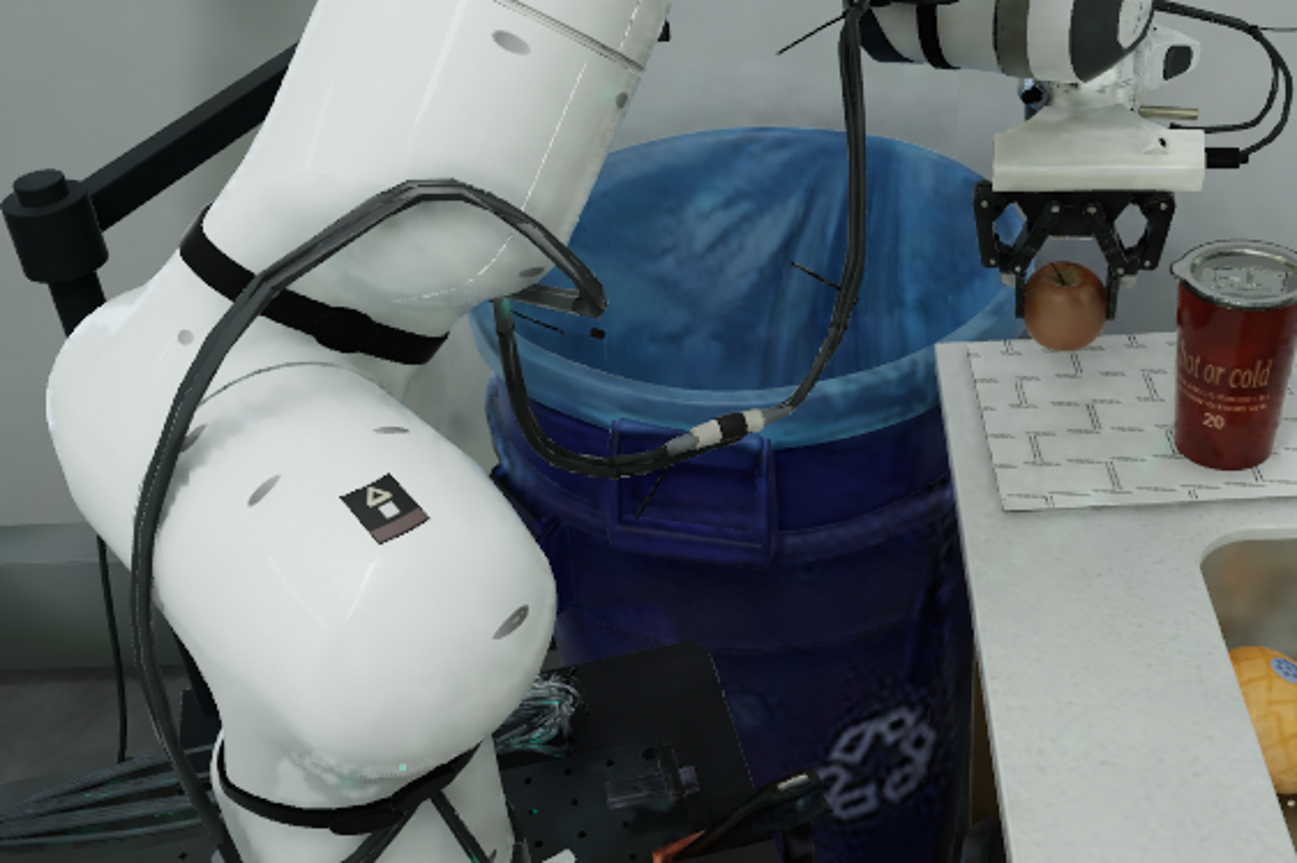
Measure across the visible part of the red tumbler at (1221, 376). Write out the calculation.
True span ~ 7.6 cm
Endpoints: (1174, 372), (1289, 384)
Apparent span = sqrt((1289 - 1174)**2 + (384 - 372)**2) = 116 px
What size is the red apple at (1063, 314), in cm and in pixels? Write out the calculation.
True span ~ 7.0 cm
Endpoints: (1063, 261), (1063, 353)
Apparent span = 353 - 261 = 92 px
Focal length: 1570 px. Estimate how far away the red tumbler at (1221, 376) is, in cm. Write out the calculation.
Distance = focal length * true span / apparent span = 1570 * 7.6 / 116 = 102.9 cm
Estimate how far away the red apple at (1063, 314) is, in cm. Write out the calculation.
Distance = focal length * true span / apparent span = 1570 * 7.0 / 92 = 119.5 cm
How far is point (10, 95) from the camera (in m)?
1.83
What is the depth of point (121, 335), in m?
0.56
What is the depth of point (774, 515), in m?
1.34
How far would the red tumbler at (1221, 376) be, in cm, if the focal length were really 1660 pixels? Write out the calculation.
Distance = focal length * true span / apparent span = 1660 * 7.6 / 116 = 108.8 cm
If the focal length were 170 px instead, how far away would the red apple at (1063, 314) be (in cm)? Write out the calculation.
Distance = focal length * true span / apparent span = 170 * 7.0 / 92 = 12.9 cm
